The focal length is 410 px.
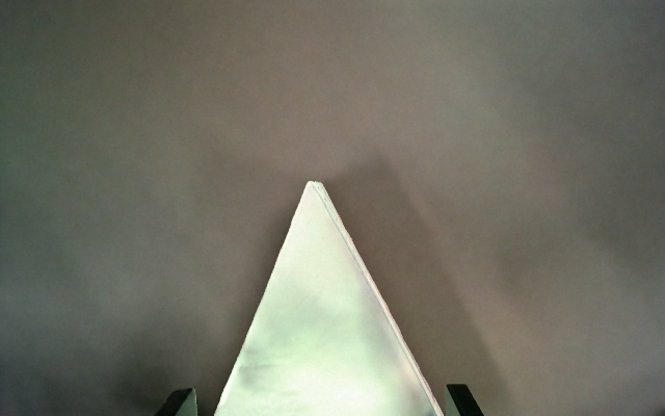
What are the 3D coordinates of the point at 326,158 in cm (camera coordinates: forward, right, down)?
(20.9, -0.3, -2.5)

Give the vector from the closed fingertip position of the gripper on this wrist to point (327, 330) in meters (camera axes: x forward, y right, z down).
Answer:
(0.010, 0.002, -0.022)

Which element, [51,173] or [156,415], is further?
[51,173]

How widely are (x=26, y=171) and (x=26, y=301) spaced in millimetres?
69

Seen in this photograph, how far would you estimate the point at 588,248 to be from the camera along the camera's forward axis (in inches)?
8.19

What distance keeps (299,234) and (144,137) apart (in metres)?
0.107

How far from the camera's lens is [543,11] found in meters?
0.202

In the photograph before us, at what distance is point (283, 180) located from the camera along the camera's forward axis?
0.210m

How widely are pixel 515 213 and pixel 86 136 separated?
0.224m

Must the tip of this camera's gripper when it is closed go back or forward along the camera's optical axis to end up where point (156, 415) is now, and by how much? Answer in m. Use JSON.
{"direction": "back", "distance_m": 0.029}

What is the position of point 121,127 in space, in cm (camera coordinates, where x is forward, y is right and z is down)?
(21.1, -10.9, -4.1)

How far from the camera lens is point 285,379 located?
0.541 feet

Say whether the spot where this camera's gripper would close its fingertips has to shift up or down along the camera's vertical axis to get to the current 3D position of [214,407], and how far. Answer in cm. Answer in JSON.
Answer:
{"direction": "down", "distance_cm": 3.5}

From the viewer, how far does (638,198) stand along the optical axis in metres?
0.206

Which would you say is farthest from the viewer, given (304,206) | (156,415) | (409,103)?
(409,103)

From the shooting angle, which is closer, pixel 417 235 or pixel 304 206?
pixel 304 206

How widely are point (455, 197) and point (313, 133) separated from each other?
0.260ft

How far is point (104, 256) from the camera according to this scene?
0.216 m

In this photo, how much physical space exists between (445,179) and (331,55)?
3.33 inches

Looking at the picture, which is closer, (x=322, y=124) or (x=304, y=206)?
(x=304, y=206)

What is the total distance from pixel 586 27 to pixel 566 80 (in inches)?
1.06

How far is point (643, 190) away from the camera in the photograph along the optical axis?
0.206 m

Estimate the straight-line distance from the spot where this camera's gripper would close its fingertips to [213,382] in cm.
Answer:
9.0

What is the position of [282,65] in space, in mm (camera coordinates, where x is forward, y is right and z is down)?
(207, -25, -72)

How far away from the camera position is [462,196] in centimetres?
20.8

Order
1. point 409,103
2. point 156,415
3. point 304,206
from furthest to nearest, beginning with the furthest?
point 409,103 → point 304,206 → point 156,415

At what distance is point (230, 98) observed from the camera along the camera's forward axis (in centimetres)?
20.9
